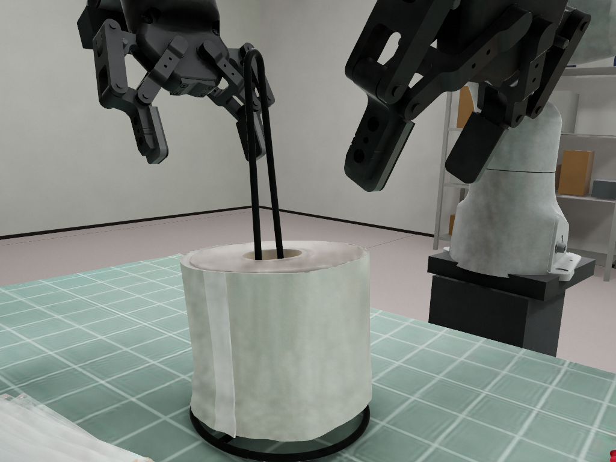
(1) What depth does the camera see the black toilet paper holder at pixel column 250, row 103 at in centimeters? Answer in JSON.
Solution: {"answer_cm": 32.5}
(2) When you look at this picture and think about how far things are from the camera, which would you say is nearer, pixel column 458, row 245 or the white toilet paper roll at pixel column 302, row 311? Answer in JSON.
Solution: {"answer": "white toilet paper roll at pixel column 302, row 311"}
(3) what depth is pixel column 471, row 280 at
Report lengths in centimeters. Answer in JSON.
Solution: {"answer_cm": 73.5}
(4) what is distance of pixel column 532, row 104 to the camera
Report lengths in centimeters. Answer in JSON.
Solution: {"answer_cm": 29.7}
